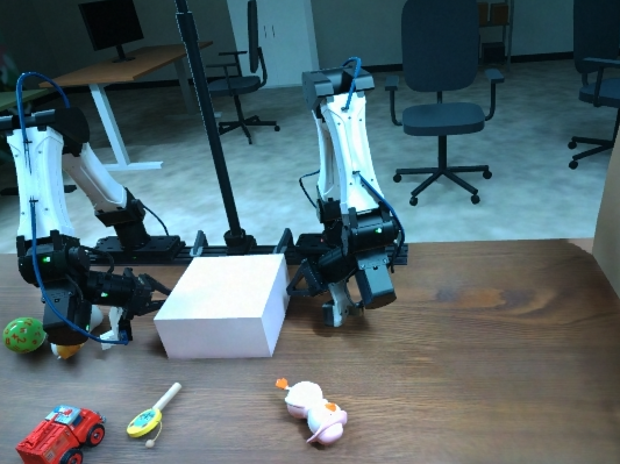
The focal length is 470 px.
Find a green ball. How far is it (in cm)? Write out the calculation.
Position in the image: (19, 330)
Endpoints: (24, 317), (24, 352)
Span in pixels = 352 - 317 = 35 px
Actual span ≈ 6.3 cm
Depth = focal length * actual span / span in pixels = 470 * 6.3 / 35 = 84.6 cm
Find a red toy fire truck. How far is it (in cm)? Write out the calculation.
Position in the image: (63, 438)
Endpoints: (45, 420), (82, 458)
Span in pixels = sqrt((82 - 45)^2 + (458 - 420)^2) = 53 px
Actual span ≈ 7.6 cm
Depth = focal length * actual span / span in pixels = 470 * 7.6 / 53 = 67.4 cm
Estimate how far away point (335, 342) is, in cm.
83.2
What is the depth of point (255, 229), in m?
2.760
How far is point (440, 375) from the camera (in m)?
0.747
